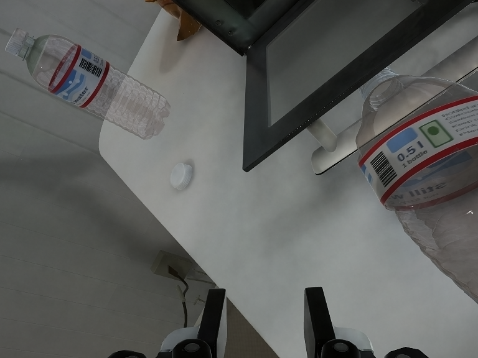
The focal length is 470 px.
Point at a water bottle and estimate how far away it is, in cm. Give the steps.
Position in the image: (135, 107)
Endpoints: (80, 107), (107, 62)
Size in pixels = √((107 − 80)² + (107 − 62)²) = 52 px
True size ≈ 6.2 cm
Distance = focal length × true size ÷ size in pixels = 470 × 6.2 ÷ 52 = 56.0 cm
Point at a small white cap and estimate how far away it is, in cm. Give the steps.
Position in the image: (183, 173)
Endpoints: (177, 188), (185, 164)
Size in pixels = √((185 − 177)² + (188 − 164)²) = 25 px
True size ≈ 2.8 cm
Distance = focal length × true size ÷ size in pixels = 470 × 2.8 ÷ 25 = 52.6 cm
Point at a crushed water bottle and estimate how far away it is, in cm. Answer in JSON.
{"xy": [422, 147], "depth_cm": 24.7}
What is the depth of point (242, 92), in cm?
49.7
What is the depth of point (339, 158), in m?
0.33
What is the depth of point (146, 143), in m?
0.62
